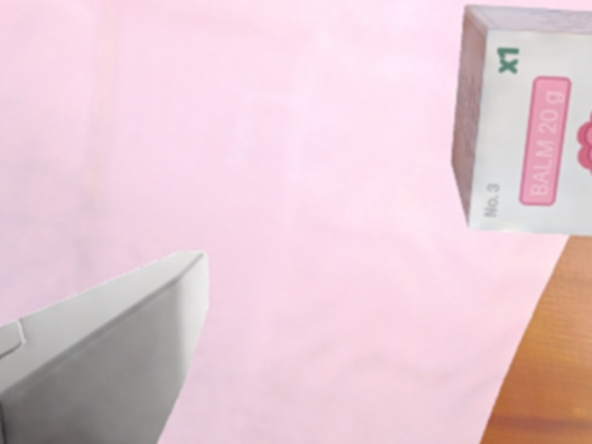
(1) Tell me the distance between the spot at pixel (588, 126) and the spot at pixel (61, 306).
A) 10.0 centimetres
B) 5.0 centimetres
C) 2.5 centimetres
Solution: A)
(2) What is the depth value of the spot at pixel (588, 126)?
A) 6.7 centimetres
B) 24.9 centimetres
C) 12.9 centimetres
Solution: C)
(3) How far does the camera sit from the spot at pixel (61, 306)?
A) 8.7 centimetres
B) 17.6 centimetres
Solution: A)
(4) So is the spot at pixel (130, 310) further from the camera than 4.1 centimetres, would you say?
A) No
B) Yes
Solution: B)
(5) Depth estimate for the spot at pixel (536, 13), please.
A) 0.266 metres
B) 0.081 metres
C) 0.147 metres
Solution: C)
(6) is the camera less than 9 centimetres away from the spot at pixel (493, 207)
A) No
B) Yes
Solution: A)
